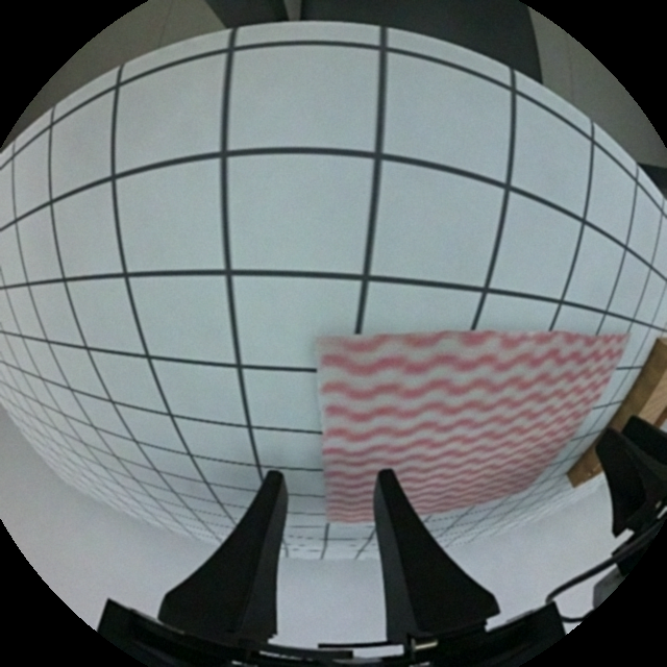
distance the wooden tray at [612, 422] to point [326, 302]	30.4 cm
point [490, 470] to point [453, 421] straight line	8.7 cm
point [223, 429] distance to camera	12.4 cm
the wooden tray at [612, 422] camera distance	14.4 cm
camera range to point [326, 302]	8.9 cm
